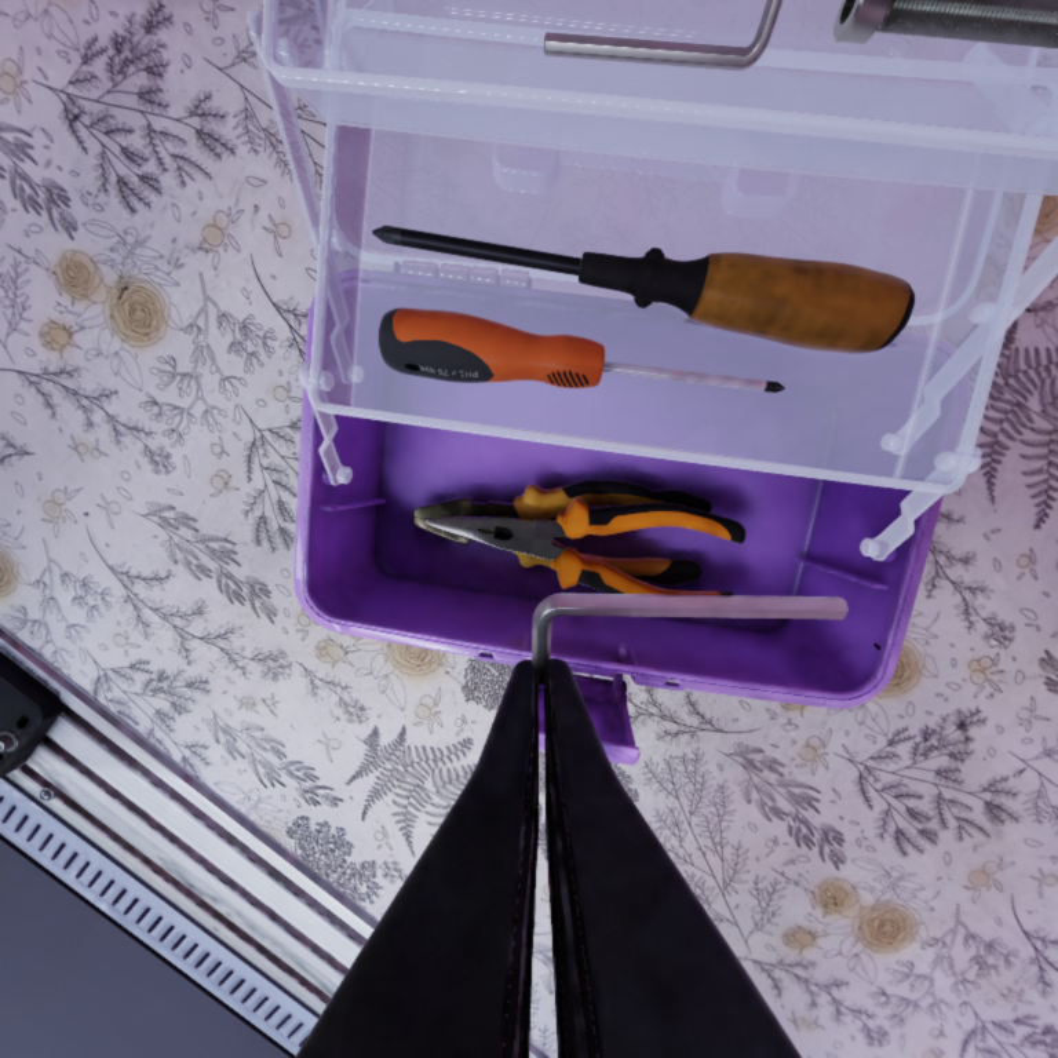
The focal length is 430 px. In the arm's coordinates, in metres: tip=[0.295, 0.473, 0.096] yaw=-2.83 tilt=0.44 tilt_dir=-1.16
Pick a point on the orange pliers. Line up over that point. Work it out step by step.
Orange pliers: at (587, 575)
Spot straight below the gripper: (549, 558)
Error right in the image ≈ 0.019 m
Error up in the image ≈ -0.004 m
Image right, in the arm's axes = (cos(yaw), sin(yaw)) = (cos(-2.83), sin(-2.83)) = (-0.952, -0.307)
Image up, in the arm's axes = (-sin(yaw), cos(yaw)) = (0.307, -0.952)
Move = error right × image right + error up × image up = 0.019 × (-0.952, -0.307) + (-0.004) × (0.307, -0.952) = (-0.019, -0.002) m
New position = tip + move = (0.295, 0.473) + (-0.019, -0.002) = (0.276, 0.471) m
Length of the move = √((-0.019)² + (-0.002)²) = 0.019 m
Lined up to begin with (within 0.02 m)? 0.019 < 0.02, so yes
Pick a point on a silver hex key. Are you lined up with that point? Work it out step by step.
Silver hex key: at (573, 46)
Spot straight below the gripper: (549, 558)
Error right in the image ≈ 0.007 m
Error up in the image ≈ 0.170 m
Image right, in the arm's axes = (cos(yaw), sin(yaw)) = (cos(-2.83), sin(-2.83)) = (-0.952, -0.307)
Image up, in the arm's axes = (-sin(yaw), cos(yaw)) = (0.307, -0.952)
Move = error right × image right + error up × image up = 0.007 × (-0.952, -0.307) + 0.170 × (0.307, -0.952) = (0.046, -0.164) m
New position = tip + move = (0.295, 0.473) + (0.046, -0.164) = (0.341, 0.309) m
Length of the move = √(0.046² + (-0.164)²) = 0.170 m
Lined up (within 0.02 m)? 0.170 ≥ 0.02, so no
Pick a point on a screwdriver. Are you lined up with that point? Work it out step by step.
Screwdriver: at (711, 298)
Spot straight below the gripper: (549, 558)
Error right in the image ≈ 0.056 m
Error up in the image ≈ 0.107 m
Image right, in the arm's axes = (cos(yaw), sin(yaw)) = (cos(-2.83), sin(-2.83)) = (-0.952, -0.307)
Image up, in the arm's axes = (-sin(yaw), cos(yaw)) = (0.307, -0.952)
Move = error right × image right + error up × image up = 0.056 × (-0.952, -0.307) + 0.107 × (0.307, -0.952) = (-0.020, -0.119) m
New position = tip + move = (0.295, 0.473) + (-0.020, -0.119) = (0.275, 0.354) m
Length of the move = √((-0.020)² + (-0.119)²) = 0.121 m
Lined up (within 0.02 m)? 0.121 ≥ 0.02, so no
